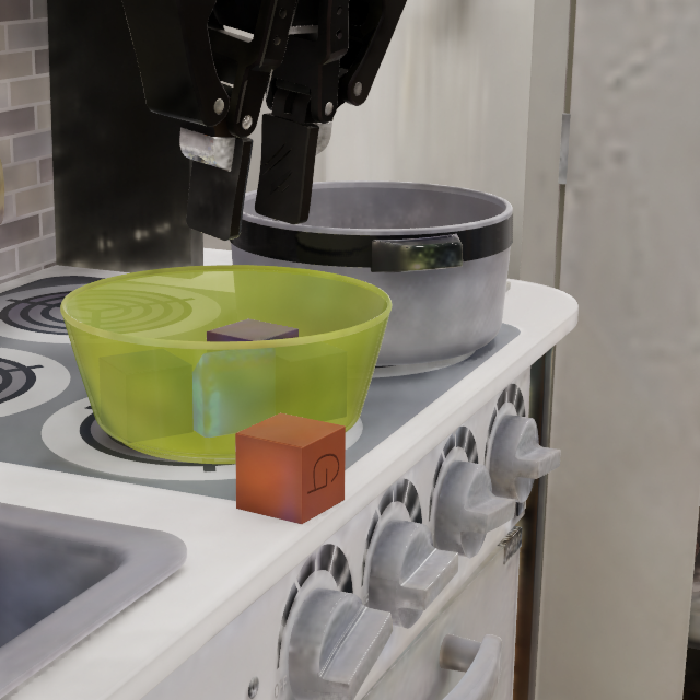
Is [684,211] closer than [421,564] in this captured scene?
No

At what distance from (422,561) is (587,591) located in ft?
2.043

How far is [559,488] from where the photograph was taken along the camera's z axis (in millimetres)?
1180

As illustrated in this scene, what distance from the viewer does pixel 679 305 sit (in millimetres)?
1110

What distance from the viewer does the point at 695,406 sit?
112.2 cm

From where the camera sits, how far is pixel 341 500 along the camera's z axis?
1.652 ft

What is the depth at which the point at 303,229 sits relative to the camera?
0.638m

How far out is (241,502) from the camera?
0.495 metres

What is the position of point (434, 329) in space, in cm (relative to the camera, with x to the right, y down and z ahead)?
(3.5, -0.8, 65.0)

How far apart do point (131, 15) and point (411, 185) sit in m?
0.253

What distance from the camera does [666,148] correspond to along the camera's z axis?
3.568 ft

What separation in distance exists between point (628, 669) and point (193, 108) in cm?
78.8

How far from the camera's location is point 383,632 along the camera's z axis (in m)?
0.534

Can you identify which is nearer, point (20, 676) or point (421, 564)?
point (20, 676)

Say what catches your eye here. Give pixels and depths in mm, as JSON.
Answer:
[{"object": "hob knob", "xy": [419, 564], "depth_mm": 593}, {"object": "orange cube", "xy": [303, 451], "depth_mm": 479}]

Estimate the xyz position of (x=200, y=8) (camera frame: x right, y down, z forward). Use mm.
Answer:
(-48, -111, 506)

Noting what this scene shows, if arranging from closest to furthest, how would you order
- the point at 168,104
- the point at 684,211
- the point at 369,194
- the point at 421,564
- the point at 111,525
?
the point at 111,525 → the point at 168,104 → the point at 421,564 → the point at 369,194 → the point at 684,211

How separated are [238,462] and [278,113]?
0.155 m
